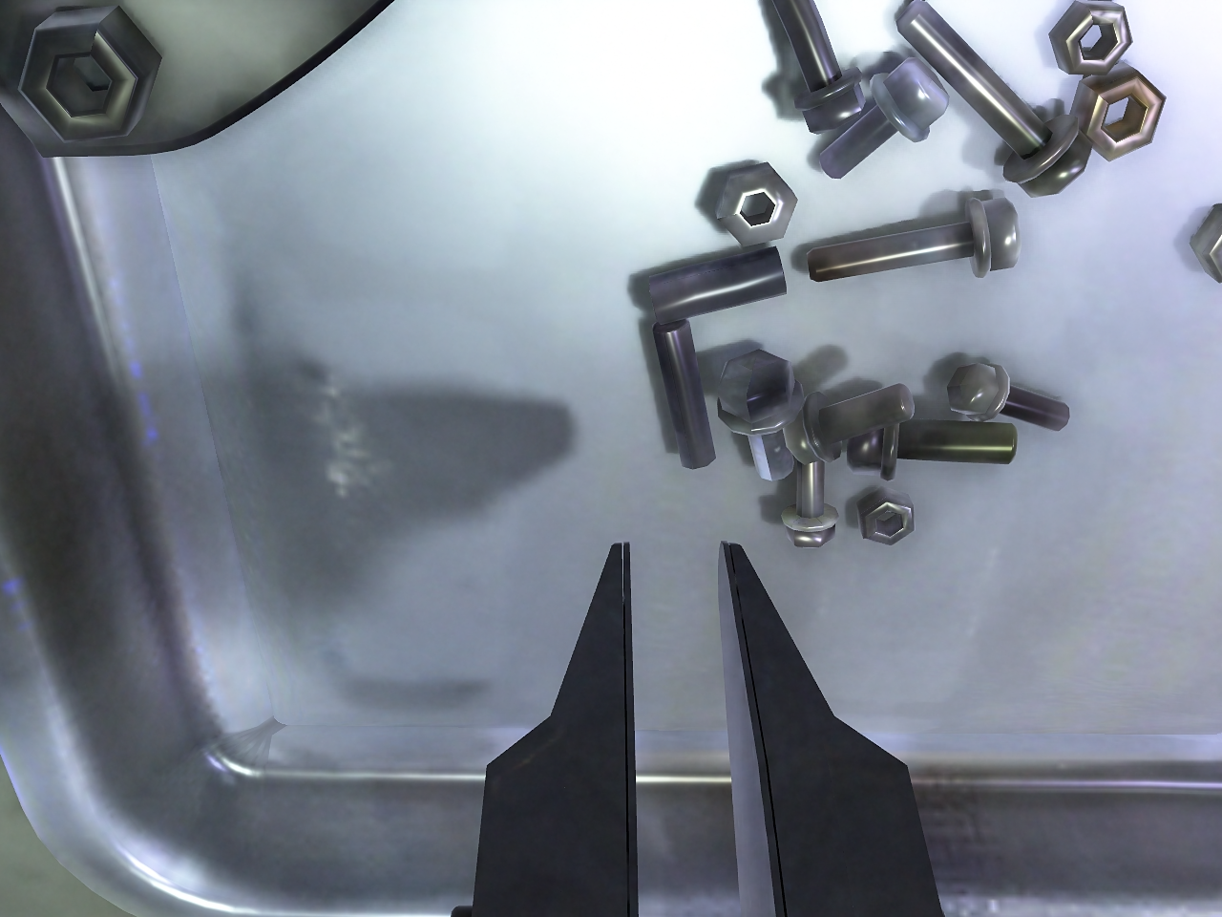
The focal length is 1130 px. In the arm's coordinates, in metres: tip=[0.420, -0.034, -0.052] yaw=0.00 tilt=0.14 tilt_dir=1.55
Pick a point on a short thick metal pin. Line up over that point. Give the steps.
Short thick metal pin: at (767, 283)
Going straight down, the gripper lands at: (663, 429)
Offset right in the picture ≈ 0.011 m
Offset up in the picture ≈ 0.023 m
Picture right, in the arm's axes = (cos(yaw), sin(yaw)) = (cos(0.00), sin(0.00)) = (1.000, 0.000)
Picture up, in the arm's axes = (-sin(yaw), cos(yaw)) = (0.000, 1.000)
Move = offset right × picture right + offset up × picture up = 0.011 × (1.000, 0.000) + 0.023 × (0.000, 1.000) = (0.011, 0.023) m
New position = tip + move = (0.420, -0.034) + (0.011, 0.023) = (0.431, -0.011) m
Distance to move = √(0.011² + 0.023²) = 0.025 m
Lined up before moving (within 0.02 m)? 0.025 ≥ 0.02, so no
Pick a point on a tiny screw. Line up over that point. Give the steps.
Tiny screw: at (1033, 140)
Going straight down, the gripper lands at: (663, 429)
Offset right in the picture ≈ 0.038 m
Offset up in the picture ≈ 0.039 m
Picture right, in the arm's axes = (cos(yaw), sin(yaw)) = (cos(0.00), sin(0.00)) = (1.000, 0.000)
Picture up, in the arm's axes = (-sin(yaw), cos(yaw)) = (0.000, 1.000)
Move = offset right × picture right + offset up × picture up = 0.038 × (1.000, 0.000) + 0.039 × (0.000, 1.000) = (0.038, 0.039) m
New position = tip + move = (0.420, -0.034) + (0.038, 0.039) = (0.458, 0.005) m
Distance to move = √(0.038² + 0.039²) = 0.054 m
Lined up before moving (within 0.02 m)? 0.054 ≥ 0.02, so no
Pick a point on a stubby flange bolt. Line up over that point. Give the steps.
Stubby flange bolt: at (761, 379)
Going straight down, the gripper lands at: (663, 429)
Offset right in the picture ≈ 0.011 m
Offset up in the picture ≈ 0.011 m
Picture right, in the arm's axes = (cos(yaw), sin(yaw)) = (cos(0.00), sin(0.00)) = (1.000, 0.000)
Picture up, in the arm's axes = (-sin(yaw), cos(yaw)) = (0.000, 1.000)
Move = offset right × picture right + offset up × picture up = 0.011 × (1.000, 0.000) + 0.011 × (0.000, 1.000) = (0.011, 0.011) m
New position = tip + move = (0.420, -0.034) + (0.011, 0.011) = (0.431, -0.023) m
Distance to move = √(0.011² + 0.011²) = 0.016 m
Lined up before moving (within 0.02 m)? 0.016 < 0.02, so yes
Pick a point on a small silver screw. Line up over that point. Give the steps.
Small silver screw: at (903, 110)
Going straight down, the gripper lands at: (663, 429)
Offset right in the picture ≈ 0.023 m
Offset up in the picture ≈ 0.043 m
Picture right, in the arm's axes = (cos(yaw), sin(yaw)) = (cos(0.00), sin(0.00)) = (1.000, 0.000)
Picture up, in the arm's axes = (-sin(yaw), cos(yaw)) = (0.000, 1.000)
Move = offset right × picture right + offset up × picture up = 0.023 × (1.000, 0.000) + 0.043 × (0.000, 1.000) = (0.023, 0.043) m
New position = tip + move = (0.420, -0.034) + (0.023, 0.043) = (0.443, 0.009) m
Distance to move = √(0.023² + 0.043²) = 0.049 m
Lined up before moving (within 0.02 m)? 0.049 ≥ 0.02, so no
